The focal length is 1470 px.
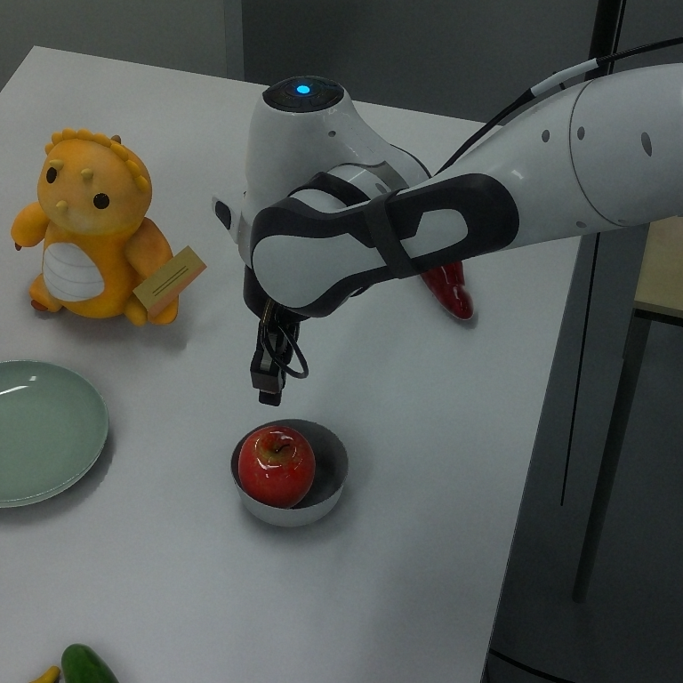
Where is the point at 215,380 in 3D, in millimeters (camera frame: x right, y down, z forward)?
(-139, 43, 1624)

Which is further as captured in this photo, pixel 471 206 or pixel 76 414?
pixel 76 414

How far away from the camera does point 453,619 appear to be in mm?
1411

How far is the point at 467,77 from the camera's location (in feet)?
10.900

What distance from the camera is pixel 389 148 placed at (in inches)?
48.78

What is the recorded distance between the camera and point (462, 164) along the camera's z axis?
1080mm

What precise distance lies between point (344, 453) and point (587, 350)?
1.313 metres

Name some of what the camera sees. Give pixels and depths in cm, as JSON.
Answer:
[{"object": "red apple", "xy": [269, 478], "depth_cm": 144.3}, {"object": "yellow dinosaur plush toy", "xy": [103, 179], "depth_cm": 152.8}]

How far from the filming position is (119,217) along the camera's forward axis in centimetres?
154.7

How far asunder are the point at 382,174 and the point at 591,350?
157.7 cm

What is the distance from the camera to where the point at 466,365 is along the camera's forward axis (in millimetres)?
1646

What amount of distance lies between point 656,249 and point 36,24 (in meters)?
1.207

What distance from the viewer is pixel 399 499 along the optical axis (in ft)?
4.961

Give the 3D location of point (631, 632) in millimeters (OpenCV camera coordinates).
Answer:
(453, 454, 2299)

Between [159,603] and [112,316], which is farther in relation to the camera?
[112,316]

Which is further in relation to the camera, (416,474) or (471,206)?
(416,474)

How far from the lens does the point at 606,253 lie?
9.564 ft

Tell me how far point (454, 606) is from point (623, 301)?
1.500 meters
